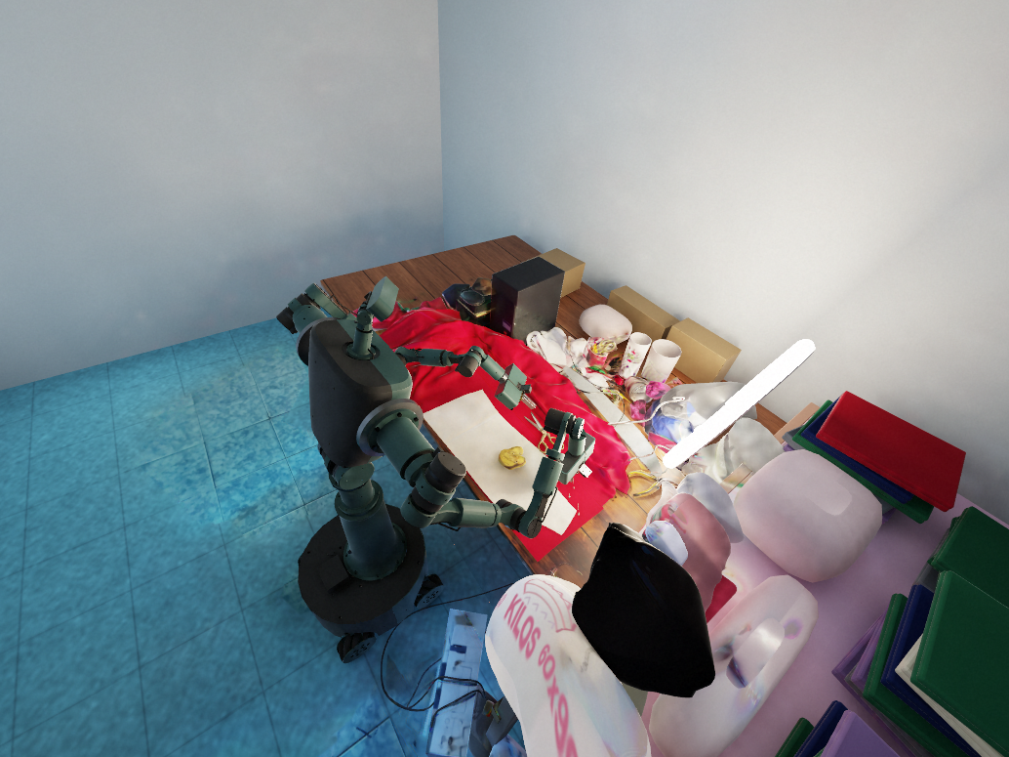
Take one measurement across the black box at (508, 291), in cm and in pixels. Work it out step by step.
True span ≈ 38.4 cm
Edges: (477, 278), (557, 311)
Apparent span = √((557 - 477)² + (311 - 278)²) = 87 px
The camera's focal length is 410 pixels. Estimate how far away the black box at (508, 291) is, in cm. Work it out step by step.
Distance from the camera = focal length × true span / apparent span = 410 × 38.4 / 87 = 181.0 cm
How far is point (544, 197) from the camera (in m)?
2.347
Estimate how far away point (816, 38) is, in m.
1.192
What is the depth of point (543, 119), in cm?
214.8
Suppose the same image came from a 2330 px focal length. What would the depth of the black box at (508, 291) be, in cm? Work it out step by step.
Distance from the camera = focal length × true span / apparent span = 2330 × 38.4 / 87 = 1028.4 cm
